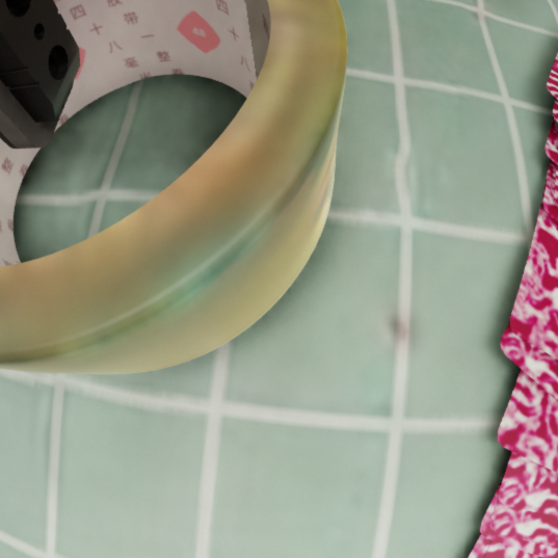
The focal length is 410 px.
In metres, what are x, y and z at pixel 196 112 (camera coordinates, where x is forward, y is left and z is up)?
(0.104, 0.022, 0.045)

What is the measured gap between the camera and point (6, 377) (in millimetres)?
88

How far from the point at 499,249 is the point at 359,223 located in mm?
39

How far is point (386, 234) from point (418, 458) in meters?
0.05

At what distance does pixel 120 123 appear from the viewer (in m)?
0.10

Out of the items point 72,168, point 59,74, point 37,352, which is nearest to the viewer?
point 37,352

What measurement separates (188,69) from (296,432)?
0.10 meters

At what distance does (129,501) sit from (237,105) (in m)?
0.10

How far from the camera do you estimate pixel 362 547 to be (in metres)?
0.08

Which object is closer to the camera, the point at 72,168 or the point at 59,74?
the point at 59,74

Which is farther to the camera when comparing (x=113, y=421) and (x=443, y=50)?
(x=443, y=50)

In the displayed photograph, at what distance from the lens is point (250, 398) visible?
8.6 centimetres

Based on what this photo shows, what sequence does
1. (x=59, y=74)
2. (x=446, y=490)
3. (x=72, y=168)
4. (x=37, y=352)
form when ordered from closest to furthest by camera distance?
(x=37, y=352), (x=59, y=74), (x=446, y=490), (x=72, y=168)

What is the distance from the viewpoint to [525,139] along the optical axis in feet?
0.34

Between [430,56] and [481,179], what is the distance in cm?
4.5

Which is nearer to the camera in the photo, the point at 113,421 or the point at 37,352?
the point at 37,352

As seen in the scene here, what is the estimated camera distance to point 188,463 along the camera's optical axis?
81mm

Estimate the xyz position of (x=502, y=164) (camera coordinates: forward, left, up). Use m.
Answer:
(0.103, -0.064, 0.032)

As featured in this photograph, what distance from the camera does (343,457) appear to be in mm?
83

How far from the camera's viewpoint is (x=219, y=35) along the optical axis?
87mm

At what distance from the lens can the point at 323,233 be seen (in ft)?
0.32

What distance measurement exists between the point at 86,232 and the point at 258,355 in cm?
5.4

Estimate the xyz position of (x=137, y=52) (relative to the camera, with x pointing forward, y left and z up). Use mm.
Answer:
(98, 40, 63)
